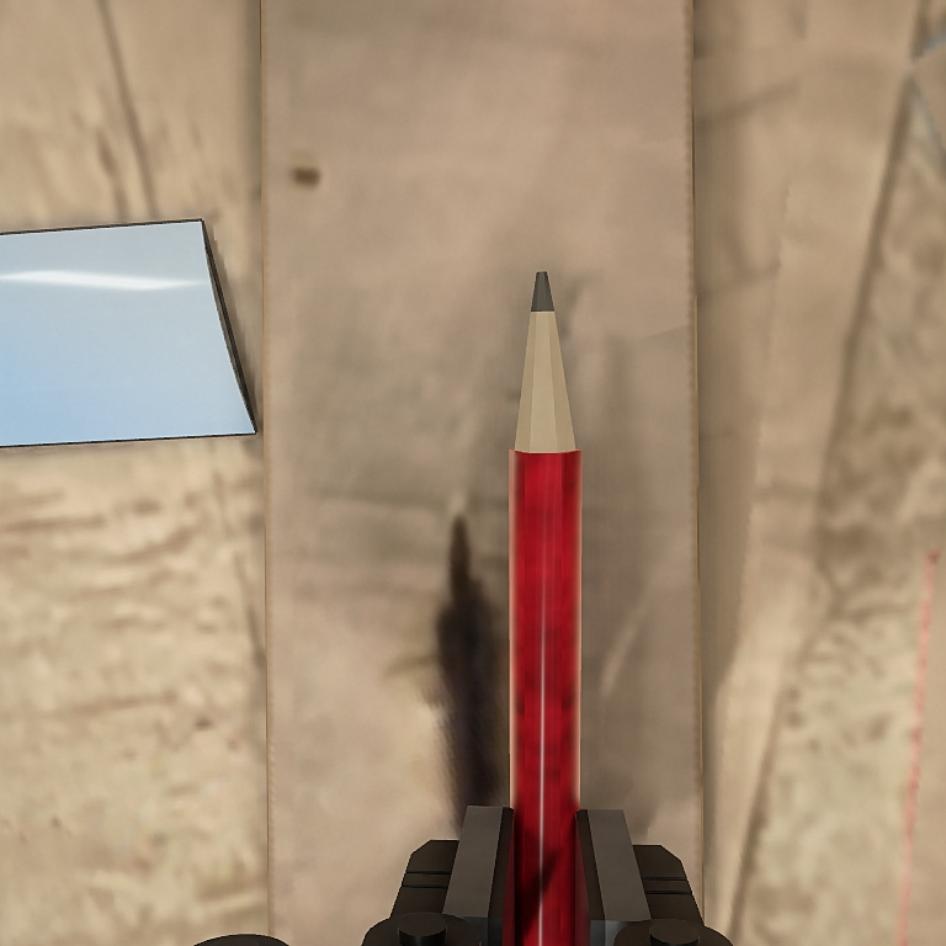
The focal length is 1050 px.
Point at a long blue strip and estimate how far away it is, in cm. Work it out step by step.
Pixel: (70, 368)
Endpoints: (118, 224), (129, 441)
Size in pixels = √((129 - 118)² + (441 - 224)²) = 217 px
Real size ≈ 3.7 cm
Depth = focal length · real size / size in pixels = 1050 · 3.7 / 217 = 17.9 cm
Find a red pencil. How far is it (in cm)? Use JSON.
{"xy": [541, 723], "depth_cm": 14.1}
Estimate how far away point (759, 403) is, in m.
0.17
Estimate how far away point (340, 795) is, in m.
0.17
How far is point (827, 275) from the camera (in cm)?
16.7
